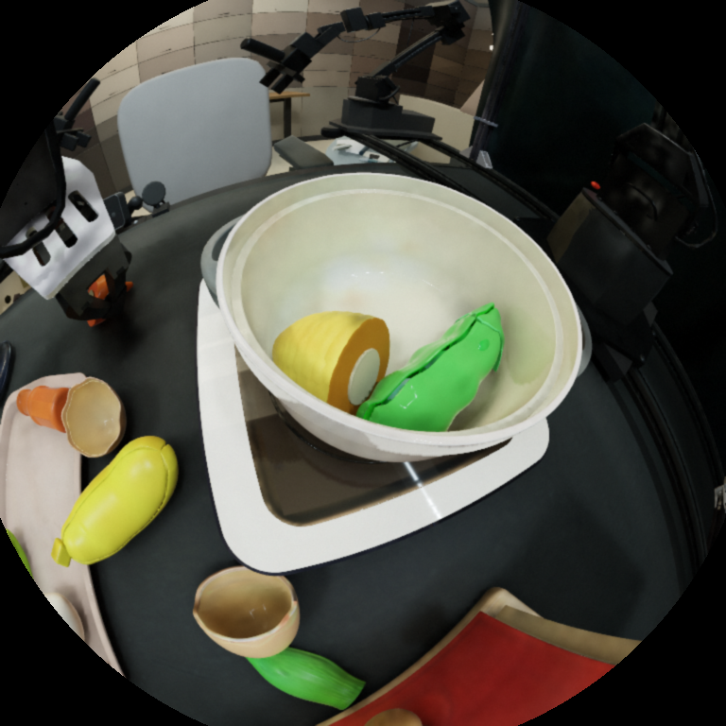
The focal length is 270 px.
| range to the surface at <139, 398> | 5.0 in |
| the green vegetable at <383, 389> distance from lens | 3.2 in |
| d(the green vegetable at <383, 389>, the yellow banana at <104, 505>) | 5.2 in |
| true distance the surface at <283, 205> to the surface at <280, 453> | 3.7 in |
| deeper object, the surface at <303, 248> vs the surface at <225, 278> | the surface at <303, 248> |
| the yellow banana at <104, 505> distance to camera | 2.7 in |
